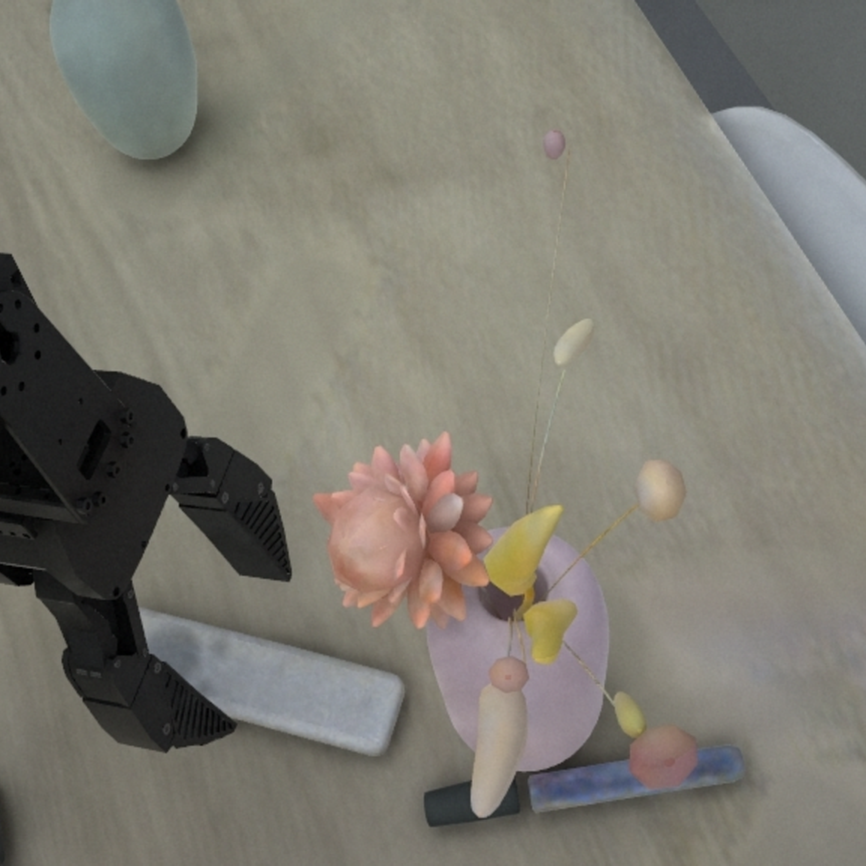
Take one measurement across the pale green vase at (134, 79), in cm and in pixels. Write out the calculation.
Physical size ≈ 7.2 cm
Opposite edges: (64, 79), (196, 79)
Size in pixels = 196 − 64 = 132 px
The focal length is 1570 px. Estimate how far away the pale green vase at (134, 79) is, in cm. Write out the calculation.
Depth = focal length × physical size / size in pixels = 1570 × 7.2 / 132 = 85.6 cm
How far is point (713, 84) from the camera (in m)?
1.87
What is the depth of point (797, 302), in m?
0.82
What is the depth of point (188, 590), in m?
0.78
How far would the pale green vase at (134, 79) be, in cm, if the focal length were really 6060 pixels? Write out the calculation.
Depth = focal length × physical size / size in pixels = 6060 × 7.2 / 132 = 330.5 cm
